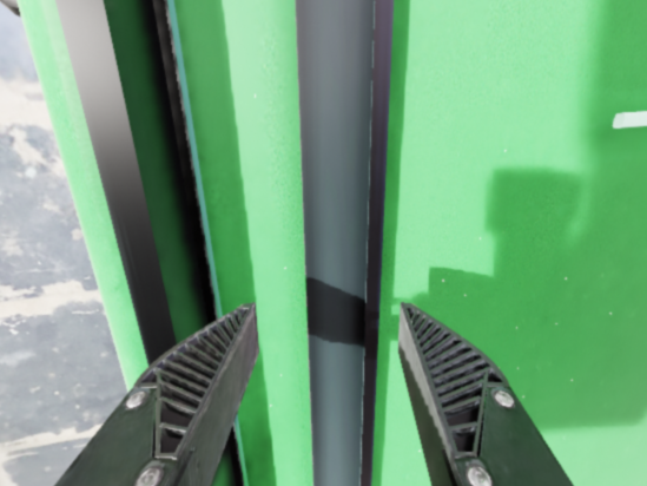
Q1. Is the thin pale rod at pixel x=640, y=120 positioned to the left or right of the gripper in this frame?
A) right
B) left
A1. A)

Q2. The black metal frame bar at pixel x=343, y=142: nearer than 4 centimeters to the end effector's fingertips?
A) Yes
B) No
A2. B)

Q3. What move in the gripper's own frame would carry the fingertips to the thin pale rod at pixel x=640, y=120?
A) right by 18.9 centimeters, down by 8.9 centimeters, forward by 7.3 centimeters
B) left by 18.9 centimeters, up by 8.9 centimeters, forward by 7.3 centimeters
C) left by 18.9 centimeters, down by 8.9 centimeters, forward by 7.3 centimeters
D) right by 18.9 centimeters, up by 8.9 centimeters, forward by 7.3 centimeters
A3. D)

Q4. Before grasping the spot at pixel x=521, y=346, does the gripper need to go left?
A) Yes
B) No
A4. B)

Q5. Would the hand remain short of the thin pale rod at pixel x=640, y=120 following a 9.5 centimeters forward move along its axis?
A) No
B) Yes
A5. A)

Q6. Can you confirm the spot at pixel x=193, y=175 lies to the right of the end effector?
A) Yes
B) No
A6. B)

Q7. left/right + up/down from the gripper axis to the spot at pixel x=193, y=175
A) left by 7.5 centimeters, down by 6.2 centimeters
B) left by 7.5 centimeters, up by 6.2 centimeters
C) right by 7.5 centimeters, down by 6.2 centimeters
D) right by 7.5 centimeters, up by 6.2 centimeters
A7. B)

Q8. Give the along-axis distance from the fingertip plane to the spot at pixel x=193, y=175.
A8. 2.9 centimeters

